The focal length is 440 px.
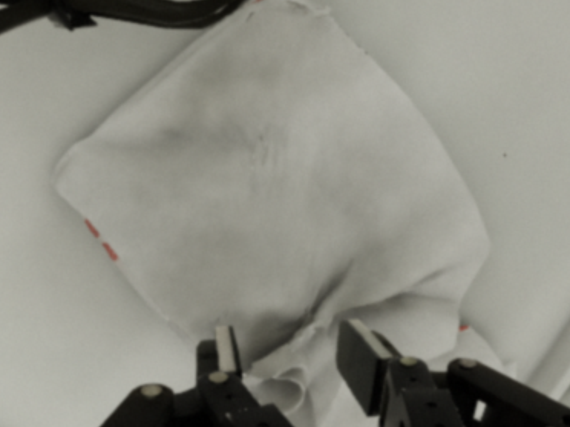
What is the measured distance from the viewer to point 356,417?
8.68 inches

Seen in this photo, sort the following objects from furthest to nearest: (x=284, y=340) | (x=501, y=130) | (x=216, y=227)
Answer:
(x=501, y=130), (x=284, y=340), (x=216, y=227)

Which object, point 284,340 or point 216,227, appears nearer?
point 216,227

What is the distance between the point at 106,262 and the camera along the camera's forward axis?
0.649 ft

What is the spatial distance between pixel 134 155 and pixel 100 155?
15 mm

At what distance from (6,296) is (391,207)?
19.2cm

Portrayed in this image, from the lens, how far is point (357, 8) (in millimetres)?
206

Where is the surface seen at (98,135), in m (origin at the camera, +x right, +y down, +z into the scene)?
(-0.081, -0.035, 0.179)

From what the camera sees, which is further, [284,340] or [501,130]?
[501,130]

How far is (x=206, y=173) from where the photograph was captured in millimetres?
172

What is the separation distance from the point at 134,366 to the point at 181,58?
155mm

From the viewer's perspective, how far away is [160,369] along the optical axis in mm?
210

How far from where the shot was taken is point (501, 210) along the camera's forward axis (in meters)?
0.236

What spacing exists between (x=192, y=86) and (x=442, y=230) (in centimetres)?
12.5

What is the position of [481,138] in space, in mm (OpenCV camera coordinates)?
(111, -42, 228)

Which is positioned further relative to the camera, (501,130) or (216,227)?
(501,130)

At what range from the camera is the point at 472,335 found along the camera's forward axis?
0.229 m

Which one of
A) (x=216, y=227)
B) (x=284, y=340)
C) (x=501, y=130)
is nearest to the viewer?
(x=216, y=227)

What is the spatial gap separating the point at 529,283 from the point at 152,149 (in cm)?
23.3

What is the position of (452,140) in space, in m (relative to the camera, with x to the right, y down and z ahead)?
(0.091, -0.039, 0.224)

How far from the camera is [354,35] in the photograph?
20.8cm

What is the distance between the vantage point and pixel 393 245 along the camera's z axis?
0.609ft

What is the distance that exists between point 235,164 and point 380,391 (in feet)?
0.340
